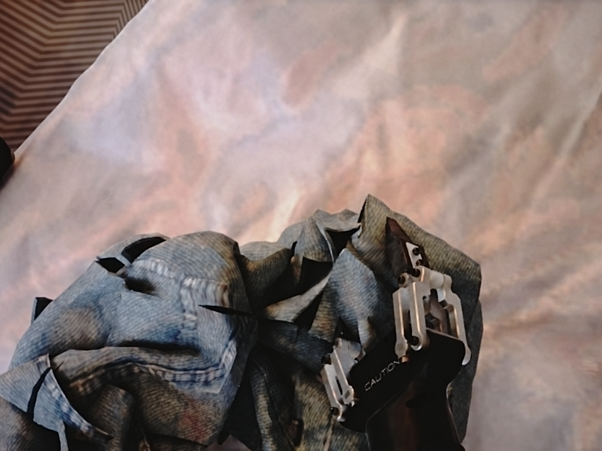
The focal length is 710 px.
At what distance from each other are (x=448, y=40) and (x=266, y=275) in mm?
384

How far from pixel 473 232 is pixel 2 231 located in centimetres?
43.6

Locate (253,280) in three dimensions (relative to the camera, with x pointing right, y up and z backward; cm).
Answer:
(-3.2, -3.7, -47.8)

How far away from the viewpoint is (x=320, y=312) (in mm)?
473

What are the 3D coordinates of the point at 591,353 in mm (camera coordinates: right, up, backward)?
(260, -115, -630)

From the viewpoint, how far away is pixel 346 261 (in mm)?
460

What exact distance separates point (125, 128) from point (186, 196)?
9.1 centimetres

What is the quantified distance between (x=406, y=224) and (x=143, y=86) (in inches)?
13.97

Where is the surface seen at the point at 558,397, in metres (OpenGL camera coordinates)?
(0.222, -0.148, -0.607)

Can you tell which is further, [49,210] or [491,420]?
[49,210]

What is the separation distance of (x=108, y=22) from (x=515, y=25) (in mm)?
527

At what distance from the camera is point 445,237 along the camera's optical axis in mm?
673

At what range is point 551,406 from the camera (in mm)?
606

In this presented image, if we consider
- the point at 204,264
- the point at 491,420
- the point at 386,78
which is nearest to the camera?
the point at 204,264

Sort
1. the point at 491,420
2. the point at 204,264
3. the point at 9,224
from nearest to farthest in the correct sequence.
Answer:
the point at 204,264 < the point at 491,420 < the point at 9,224

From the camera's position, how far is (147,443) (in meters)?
0.473

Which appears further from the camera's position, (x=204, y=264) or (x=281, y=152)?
(x=281, y=152)

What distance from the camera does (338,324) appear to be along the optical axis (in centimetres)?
47.2

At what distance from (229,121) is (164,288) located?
279 mm

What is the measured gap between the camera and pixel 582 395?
1.986 feet

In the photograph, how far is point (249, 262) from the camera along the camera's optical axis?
478 millimetres

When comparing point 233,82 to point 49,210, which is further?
point 233,82

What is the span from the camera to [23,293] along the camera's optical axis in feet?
2.109
